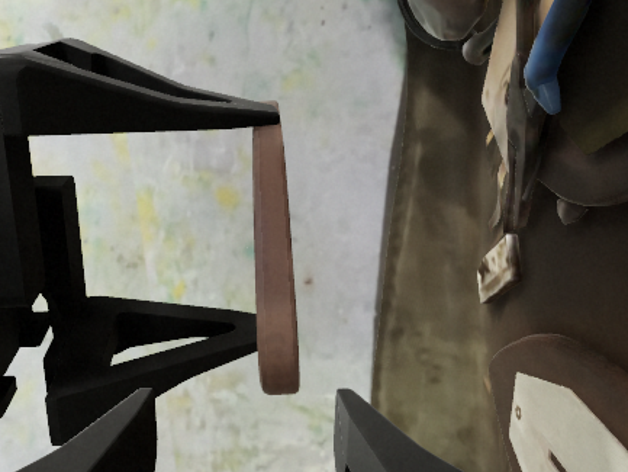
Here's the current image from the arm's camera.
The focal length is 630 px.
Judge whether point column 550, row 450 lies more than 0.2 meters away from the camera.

yes

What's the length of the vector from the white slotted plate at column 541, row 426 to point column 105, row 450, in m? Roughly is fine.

0.28

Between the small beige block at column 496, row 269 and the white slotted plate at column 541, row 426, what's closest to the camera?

white slotted plate

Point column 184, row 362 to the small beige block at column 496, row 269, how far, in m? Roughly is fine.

0.24

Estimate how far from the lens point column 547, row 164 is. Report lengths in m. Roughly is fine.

0.32

